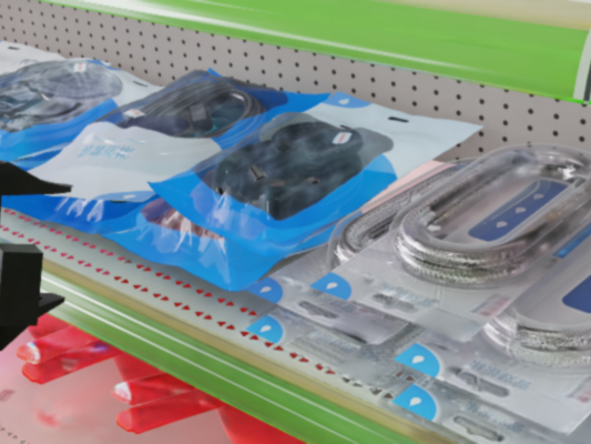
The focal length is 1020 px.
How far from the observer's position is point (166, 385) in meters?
1.029

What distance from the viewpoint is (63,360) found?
1131mm

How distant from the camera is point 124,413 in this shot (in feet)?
3.334

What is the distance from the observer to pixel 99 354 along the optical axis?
115.5 cm

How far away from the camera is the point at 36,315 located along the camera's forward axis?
22.35 inches

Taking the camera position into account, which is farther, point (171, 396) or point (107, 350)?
point (107, 350)

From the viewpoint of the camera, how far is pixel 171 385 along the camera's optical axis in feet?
3.380

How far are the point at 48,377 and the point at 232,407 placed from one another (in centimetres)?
20.7

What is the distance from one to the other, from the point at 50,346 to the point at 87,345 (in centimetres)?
6.9

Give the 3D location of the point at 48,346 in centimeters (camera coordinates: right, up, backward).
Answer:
(-26.9, -13.6, -110.0)

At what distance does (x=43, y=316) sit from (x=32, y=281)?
30.45 inches

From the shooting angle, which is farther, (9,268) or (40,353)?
(40,353)

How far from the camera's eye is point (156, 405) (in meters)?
1.033

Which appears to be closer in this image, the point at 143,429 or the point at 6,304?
the point at 6,304

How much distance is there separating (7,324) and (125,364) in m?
0.648

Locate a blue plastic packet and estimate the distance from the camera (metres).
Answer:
[263,192], 0.797 metres

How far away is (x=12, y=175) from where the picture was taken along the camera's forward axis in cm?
62.5

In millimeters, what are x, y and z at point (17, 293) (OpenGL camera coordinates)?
(-154, -40, -561)
